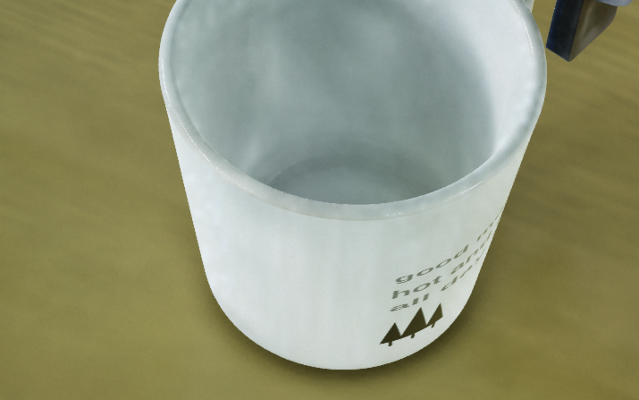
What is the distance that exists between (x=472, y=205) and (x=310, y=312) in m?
0.057

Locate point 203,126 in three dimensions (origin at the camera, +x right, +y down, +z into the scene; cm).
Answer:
(-3.0, -1.9, 66.7)

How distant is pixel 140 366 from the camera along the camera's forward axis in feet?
2.272

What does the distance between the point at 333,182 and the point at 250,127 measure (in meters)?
0.032

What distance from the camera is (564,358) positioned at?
27.49 inches

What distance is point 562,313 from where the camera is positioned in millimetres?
707

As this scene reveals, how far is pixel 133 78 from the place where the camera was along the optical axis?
75.0 centimetres

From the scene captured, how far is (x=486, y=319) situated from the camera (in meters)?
0.705

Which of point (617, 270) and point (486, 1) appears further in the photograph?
point (617, 270)

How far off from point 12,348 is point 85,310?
23 millimetres

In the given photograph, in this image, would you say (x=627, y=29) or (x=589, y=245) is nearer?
(x=589, y=245)

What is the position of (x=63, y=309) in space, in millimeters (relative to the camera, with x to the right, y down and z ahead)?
(-69, 29, 702)

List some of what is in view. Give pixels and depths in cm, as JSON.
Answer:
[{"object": "white cup", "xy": [322, 241], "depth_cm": 62.5}]

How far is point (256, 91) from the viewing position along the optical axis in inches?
27.32

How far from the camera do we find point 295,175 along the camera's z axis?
71.9 centimetres

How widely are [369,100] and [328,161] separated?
2.4 cm

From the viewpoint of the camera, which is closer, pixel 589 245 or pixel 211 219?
pixel 211 219

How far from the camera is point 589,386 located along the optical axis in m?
0.693
